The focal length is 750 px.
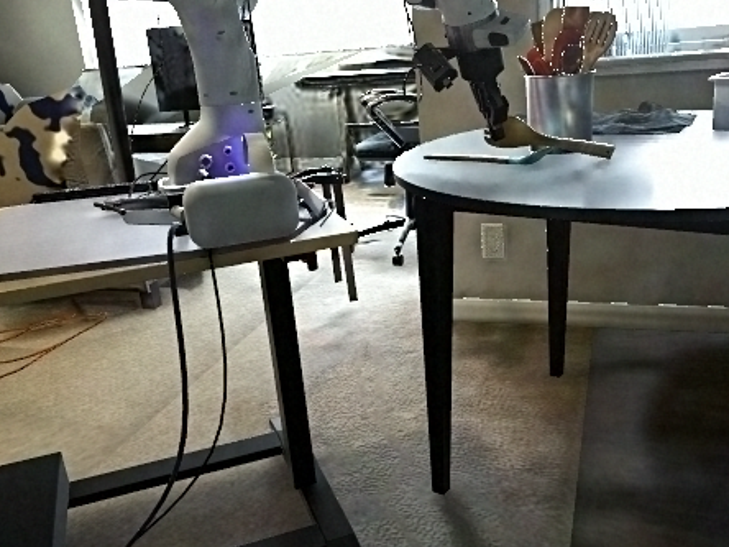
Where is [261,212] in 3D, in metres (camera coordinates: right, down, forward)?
(-0.153, -0.090, 1.123)

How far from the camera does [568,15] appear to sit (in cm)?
159.4

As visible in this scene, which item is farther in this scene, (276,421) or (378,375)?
(378,375)

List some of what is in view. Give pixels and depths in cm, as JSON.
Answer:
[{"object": "light wooden utensil", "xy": [526, 137], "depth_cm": 135.2}, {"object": "grey blue cloth", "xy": [611, 124], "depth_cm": 175.0}]

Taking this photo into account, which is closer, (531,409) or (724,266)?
(531,409)

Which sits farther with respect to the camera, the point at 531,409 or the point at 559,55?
the point at 531,409

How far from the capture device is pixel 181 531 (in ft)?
5.53

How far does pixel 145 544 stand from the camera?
1.65 metres

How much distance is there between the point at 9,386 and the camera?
2.52 meters

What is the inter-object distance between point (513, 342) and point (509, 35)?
1493 mm

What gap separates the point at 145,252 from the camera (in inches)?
45.40

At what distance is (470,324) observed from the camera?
267.0 cm

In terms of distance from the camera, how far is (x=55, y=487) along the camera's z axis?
1.59m

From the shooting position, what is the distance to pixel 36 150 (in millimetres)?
2678

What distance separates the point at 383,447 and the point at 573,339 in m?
0.87

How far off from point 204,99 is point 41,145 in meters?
1.56

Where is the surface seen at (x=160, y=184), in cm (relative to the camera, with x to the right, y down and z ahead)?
(-37.6, -16.3, 139.0)

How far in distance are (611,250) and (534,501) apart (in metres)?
1.07
